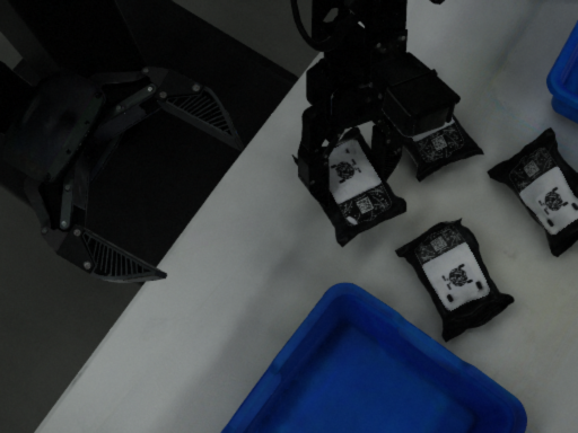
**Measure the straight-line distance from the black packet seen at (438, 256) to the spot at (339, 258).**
0.117 metres

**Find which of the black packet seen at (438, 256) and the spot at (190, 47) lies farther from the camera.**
the spot at (190, 47)

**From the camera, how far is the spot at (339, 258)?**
0.739 metres

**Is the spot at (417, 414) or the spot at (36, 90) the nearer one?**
the spot at (36, 90)

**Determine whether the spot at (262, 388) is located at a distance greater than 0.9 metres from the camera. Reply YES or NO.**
NO

